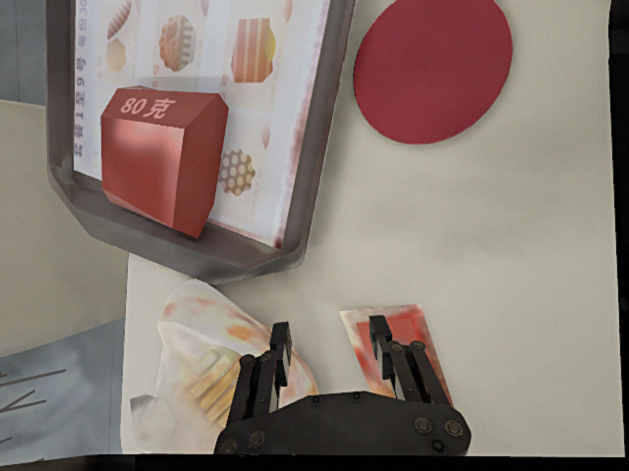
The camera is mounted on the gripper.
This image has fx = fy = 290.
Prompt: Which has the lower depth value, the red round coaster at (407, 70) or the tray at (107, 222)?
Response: the red round coaster

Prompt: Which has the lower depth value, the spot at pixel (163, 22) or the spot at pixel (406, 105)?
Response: the spot at pixel (406, 105)

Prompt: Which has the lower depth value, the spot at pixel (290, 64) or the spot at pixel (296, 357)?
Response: the spot at pixel (290, 64)

